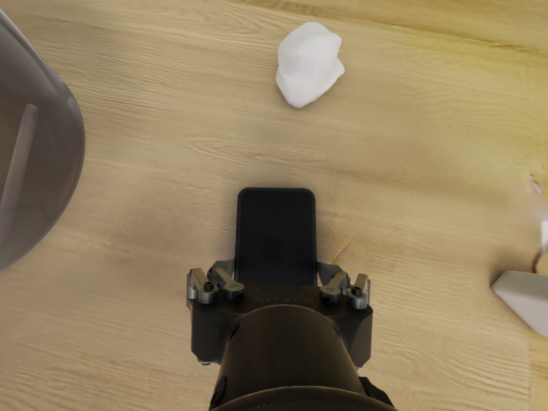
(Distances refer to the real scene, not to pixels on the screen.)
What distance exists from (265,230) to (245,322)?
136 millimetres

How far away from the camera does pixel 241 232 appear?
0.706 feet

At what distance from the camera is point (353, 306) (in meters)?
0.108

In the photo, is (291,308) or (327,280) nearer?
(291,308)

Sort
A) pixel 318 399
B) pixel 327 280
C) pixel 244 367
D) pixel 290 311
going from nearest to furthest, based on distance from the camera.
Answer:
pixel 318 399
pixel 244 367
pixel 290 311
pixel 327 280

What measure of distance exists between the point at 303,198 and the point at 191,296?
0.137 metres

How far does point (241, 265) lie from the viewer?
0.686 feet

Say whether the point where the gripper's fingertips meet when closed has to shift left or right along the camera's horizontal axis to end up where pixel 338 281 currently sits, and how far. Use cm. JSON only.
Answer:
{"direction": "right", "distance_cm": 3.7}

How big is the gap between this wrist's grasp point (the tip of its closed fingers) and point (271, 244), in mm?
24

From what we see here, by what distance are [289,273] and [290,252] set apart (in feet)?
0.066

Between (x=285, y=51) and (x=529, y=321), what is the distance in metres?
0.360

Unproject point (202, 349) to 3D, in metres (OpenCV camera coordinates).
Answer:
(-0.034, 0.068, 0.100)

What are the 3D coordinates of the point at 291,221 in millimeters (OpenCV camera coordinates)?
(18, 17, 219)

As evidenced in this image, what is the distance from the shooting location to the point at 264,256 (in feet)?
0.694

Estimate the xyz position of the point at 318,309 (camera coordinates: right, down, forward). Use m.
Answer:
(0.022, 0.052, 0.106)

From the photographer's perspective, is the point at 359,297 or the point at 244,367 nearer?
the point at 244,367

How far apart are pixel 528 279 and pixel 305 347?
10.73 inches

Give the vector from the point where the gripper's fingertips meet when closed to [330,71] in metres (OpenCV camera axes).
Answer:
(0.058, -0.200, 0.000)

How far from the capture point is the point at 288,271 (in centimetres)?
20.9

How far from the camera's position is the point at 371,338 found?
107 millimetres

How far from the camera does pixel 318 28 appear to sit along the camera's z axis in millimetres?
217

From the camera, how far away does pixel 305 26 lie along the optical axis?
22.0cm

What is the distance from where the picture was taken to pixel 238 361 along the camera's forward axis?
62mm

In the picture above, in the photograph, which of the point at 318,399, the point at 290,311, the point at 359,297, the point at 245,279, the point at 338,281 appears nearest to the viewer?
the point at 318,399

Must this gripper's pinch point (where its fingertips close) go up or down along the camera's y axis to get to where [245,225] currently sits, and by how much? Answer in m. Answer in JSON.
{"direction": "up", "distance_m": 0.039}

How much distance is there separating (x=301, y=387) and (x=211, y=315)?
73 mm

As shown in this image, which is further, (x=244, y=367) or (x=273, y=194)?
(x=273, y=194)
